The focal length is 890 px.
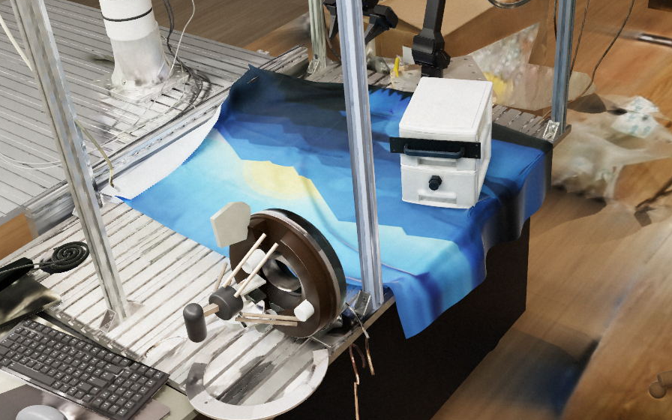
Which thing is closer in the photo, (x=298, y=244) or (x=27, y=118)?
(x=298, y=244)

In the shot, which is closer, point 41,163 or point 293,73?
point 41,163

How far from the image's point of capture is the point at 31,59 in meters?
1.452

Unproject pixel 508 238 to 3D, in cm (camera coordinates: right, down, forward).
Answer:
(40.5, 6.6, 209.4)

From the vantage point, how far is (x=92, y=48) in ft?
8.974

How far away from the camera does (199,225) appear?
6.645 feet

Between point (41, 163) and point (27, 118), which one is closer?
point (41, 163)

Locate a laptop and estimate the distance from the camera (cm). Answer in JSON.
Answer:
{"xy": [13, 307], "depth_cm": 180.9}

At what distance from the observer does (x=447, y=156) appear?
1.892m

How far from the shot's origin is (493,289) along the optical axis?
7.794 feet

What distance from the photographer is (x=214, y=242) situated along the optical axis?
196.3 cm

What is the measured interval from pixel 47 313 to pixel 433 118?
919 millimetres

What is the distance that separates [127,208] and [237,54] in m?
0.716

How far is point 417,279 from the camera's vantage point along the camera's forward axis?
1.807 m

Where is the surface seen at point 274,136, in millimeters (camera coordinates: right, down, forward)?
(-162, -192, 2334)

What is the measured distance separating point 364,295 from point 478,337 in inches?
29.69

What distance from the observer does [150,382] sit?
5.301 ft

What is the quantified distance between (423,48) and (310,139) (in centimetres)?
39.4

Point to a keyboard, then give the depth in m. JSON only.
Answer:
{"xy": [71, 372], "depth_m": 1.656}
